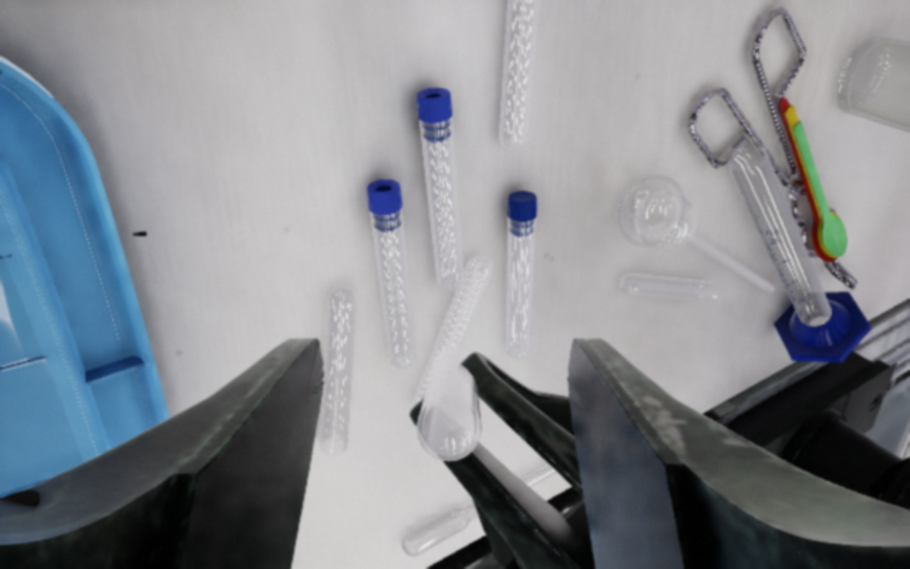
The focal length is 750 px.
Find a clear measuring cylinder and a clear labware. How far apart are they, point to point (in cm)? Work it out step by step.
Clear measuring cylinder: pixel (808, 316), depth ≈ 46.9 cm
Clear labware: pixel (445, 406), depth ≈ 13.0 cm
Gap across the image ≈ 22.4 cm
Depth gap = 46.9 - 13.0 = 33.9 cm
Total distance = √(gap across the image² + depth gap²) = √(22.4² + 33.9²) = 40.6 cm
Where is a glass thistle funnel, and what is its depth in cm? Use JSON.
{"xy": [663, 215], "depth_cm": 37.7}
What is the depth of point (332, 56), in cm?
25.0
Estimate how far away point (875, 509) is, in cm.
6.8
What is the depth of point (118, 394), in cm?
26.1
